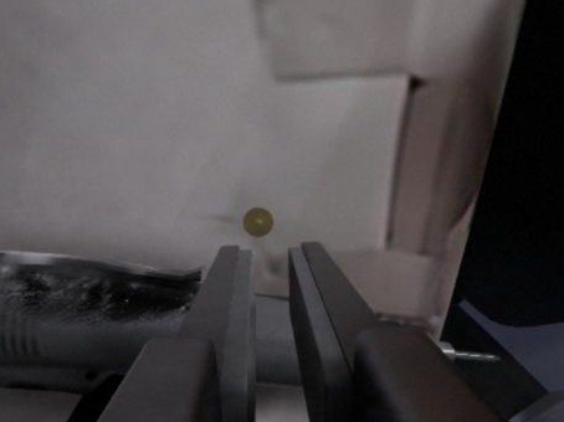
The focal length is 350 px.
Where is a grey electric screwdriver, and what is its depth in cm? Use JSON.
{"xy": [13, 307], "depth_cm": 11.8}
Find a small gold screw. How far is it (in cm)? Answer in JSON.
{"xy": [260, 226], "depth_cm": 13.5}
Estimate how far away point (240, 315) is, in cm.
5.3
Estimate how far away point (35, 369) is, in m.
0.13
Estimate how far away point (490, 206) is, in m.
0.50
